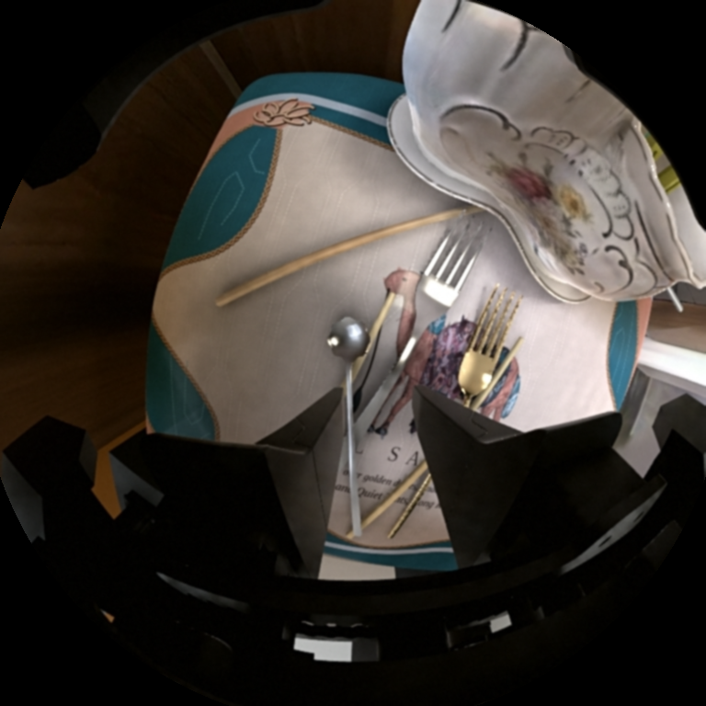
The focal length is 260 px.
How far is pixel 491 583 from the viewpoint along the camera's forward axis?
0.068ft

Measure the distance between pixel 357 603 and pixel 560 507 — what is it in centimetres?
3.5

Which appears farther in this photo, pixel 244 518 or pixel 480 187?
pixel 480 187

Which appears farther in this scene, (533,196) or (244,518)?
(533,196)

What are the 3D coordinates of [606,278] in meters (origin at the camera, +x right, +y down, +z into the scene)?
(0.117, -0.034, 0.074)

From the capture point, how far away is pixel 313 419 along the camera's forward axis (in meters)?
0.072

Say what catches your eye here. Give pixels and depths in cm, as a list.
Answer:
- gold fork [473,368]: 15.9 cm
- silver spoon [349,336]: 15.9 cm
- silver fork [438,290]: 15.1 cm
- wooden chopstick [372,330]: 15.6 cm

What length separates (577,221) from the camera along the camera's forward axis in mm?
70

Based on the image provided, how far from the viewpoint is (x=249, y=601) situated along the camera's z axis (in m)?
0.020

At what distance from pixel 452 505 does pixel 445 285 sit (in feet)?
0.412

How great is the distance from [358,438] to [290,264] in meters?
0.119

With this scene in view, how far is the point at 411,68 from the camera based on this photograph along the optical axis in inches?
2.23

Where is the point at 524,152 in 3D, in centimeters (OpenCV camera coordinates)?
(6.8, -7.9, 6.4)

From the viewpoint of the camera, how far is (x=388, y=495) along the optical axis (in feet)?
0.592

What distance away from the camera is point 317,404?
8.5cm

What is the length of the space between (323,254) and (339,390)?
0.288 feet

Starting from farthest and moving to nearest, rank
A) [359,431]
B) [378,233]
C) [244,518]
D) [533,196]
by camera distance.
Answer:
[359,431], [378,233], [533,196], [244,518]

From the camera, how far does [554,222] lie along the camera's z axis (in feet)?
0.274
